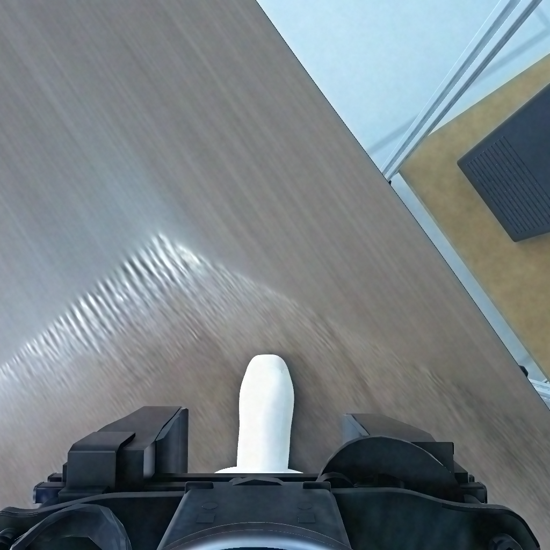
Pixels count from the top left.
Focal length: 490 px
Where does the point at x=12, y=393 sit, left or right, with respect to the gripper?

left

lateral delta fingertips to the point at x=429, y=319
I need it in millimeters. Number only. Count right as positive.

73

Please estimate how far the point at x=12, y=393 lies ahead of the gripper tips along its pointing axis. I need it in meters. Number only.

0.064

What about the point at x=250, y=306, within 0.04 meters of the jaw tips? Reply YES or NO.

NO

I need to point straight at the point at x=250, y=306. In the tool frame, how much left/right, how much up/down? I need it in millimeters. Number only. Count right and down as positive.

-8, -45

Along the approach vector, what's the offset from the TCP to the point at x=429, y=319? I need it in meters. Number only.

0.062

